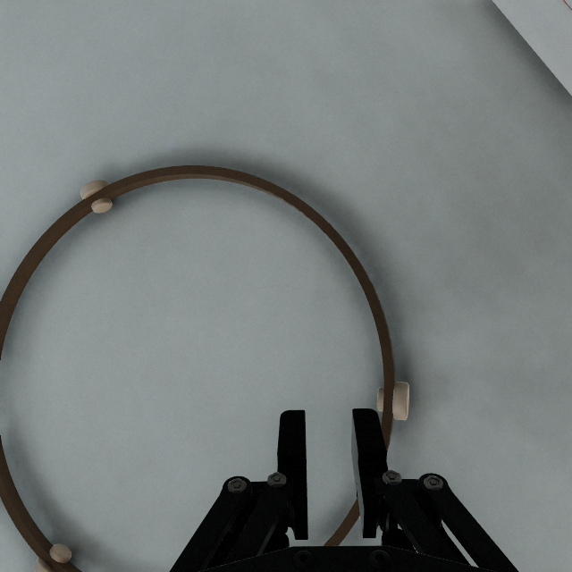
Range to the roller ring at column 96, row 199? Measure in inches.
10.5 inches from the camera.
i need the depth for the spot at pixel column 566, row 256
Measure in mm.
222 millimetres.
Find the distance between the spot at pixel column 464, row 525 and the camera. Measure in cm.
I'd say 14.4 centimetres.
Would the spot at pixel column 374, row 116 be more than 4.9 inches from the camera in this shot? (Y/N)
Y.
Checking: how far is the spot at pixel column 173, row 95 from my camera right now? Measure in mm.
Roughly 276 millimetres from the viewpoint.
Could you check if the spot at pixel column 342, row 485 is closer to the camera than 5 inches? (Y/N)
N.
